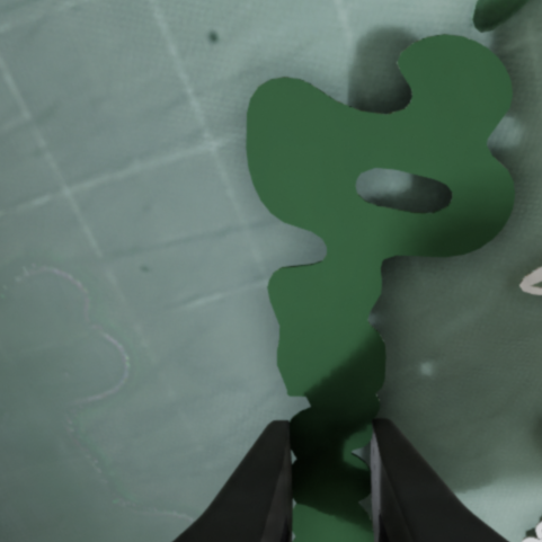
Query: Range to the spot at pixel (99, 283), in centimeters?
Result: Maybe 12 centimeters.
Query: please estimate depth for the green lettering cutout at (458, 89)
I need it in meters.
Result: Maybe 0.08 meters.
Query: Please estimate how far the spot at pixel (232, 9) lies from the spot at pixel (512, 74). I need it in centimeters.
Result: Straight line: 4 centimeters.
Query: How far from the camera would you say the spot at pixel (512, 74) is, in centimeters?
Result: The camera is 10 centimeters from the spot at pixel (512, 74).
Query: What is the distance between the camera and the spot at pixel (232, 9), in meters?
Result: Roughly 0.10 meters.
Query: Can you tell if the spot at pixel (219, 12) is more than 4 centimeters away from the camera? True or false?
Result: True
